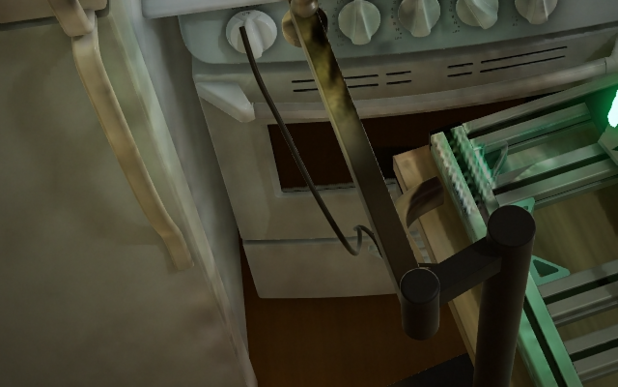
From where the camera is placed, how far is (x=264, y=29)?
1.42 m

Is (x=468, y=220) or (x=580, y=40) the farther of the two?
(x=580, y=40)

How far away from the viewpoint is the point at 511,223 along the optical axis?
0.83 m

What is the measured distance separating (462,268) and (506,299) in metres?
0.08

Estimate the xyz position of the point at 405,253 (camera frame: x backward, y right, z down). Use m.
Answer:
(-0.871, 0.071, 0.044)

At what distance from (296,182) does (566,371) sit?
68.4 cm

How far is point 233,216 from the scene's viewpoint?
2.18 m

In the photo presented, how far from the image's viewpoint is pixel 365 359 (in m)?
2.14

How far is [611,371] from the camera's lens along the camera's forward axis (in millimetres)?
1193

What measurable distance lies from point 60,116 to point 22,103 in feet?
0.14

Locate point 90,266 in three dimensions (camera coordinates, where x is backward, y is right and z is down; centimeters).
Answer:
(-151.7, -28.0, 9.3)

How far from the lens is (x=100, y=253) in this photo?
58.70 inches

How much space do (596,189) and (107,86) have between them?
54.7 centimetres

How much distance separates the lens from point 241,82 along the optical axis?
152.5 cm

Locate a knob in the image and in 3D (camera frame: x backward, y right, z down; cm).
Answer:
(359, 27), at (-140.7, 6.0, -19.6)

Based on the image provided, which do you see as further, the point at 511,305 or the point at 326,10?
the point at 326,10

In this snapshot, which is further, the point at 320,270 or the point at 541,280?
the point at 320,270

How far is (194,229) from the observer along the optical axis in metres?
1.50
